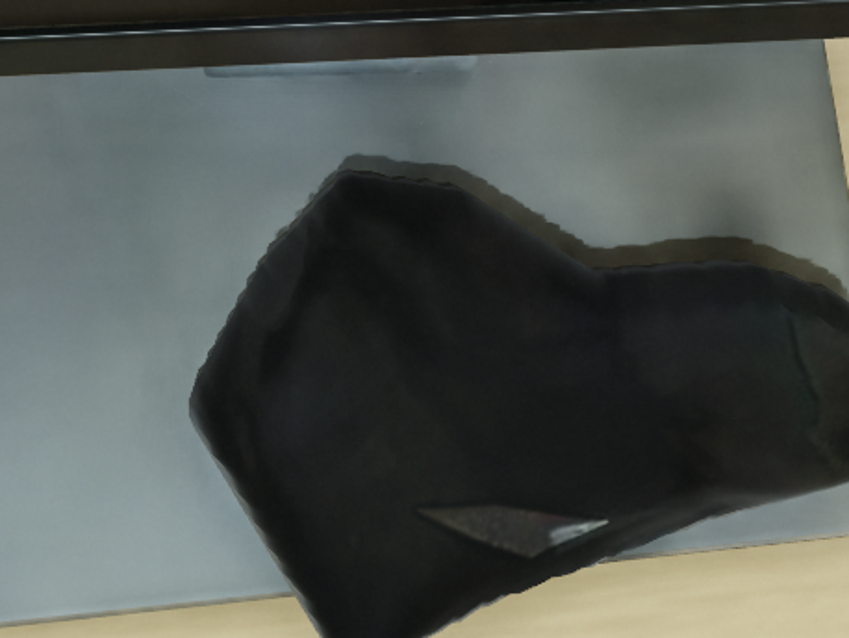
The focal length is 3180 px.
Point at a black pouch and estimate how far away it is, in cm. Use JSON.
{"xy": [464, 358], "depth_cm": 72.7}
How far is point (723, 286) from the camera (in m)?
0.73
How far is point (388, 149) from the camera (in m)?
0.81
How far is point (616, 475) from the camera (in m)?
0.74
